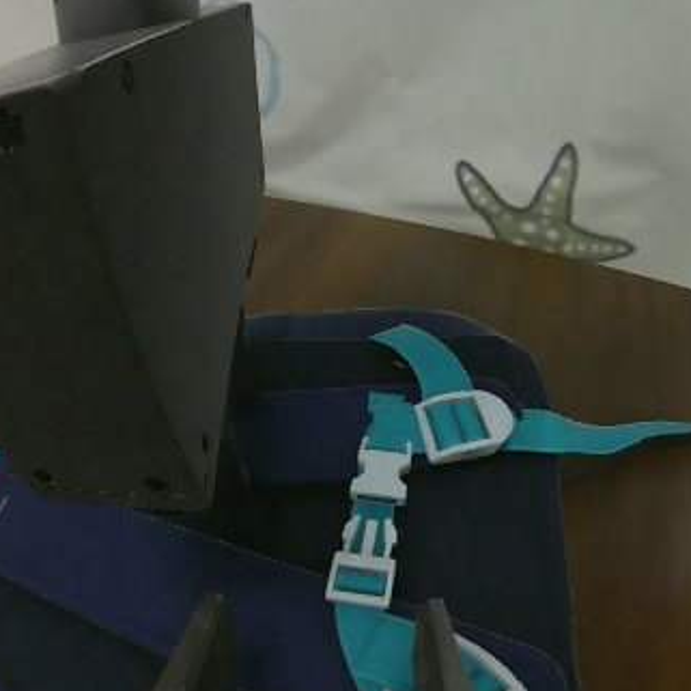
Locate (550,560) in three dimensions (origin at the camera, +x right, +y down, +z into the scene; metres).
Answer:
(0.076, 0.083, 0.159)

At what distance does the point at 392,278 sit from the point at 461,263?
0.06 m

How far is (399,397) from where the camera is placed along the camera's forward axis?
21.8 centimetres

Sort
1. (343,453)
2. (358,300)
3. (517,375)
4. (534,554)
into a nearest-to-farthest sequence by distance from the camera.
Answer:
(534,554)
(343,453)
(517,375)
(358,300)

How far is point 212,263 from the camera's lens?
106 mm

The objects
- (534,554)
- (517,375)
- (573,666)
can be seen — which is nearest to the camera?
(573,666)

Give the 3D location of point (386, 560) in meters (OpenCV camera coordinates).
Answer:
(0.013, 0.073, 0.151)

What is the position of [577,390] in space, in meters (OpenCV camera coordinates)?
(0.151, 0.032, 0.289)

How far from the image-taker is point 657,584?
0.19m

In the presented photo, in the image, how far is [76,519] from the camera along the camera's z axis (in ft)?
0.54

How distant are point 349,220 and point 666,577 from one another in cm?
39.2

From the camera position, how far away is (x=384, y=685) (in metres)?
0.12

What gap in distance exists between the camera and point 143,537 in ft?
0.53

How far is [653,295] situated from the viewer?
14.11 inches

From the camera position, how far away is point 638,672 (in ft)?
0.52

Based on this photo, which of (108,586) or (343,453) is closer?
(108,586)

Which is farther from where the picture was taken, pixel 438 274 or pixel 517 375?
pixel 438 274

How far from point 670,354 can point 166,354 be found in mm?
360

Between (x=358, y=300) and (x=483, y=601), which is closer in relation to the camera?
(x=483, y=601)

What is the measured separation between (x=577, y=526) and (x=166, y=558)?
198mm

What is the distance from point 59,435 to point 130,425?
1.7 centimetres

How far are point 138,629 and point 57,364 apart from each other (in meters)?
0.12

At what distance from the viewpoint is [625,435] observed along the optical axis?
22.4 centimetres
